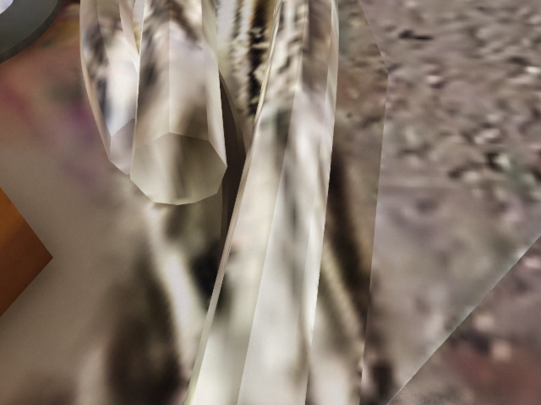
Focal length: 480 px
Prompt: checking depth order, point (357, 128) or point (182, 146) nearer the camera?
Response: Point (182, 146)

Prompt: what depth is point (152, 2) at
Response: Around 14.0 cm

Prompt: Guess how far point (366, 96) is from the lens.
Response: Around 15.2 cm

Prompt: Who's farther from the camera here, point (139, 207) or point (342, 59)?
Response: Point (342, 59)

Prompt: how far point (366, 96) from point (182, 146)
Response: Around 6.9 cm

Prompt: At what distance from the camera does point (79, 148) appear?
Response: Around 14.0 cm

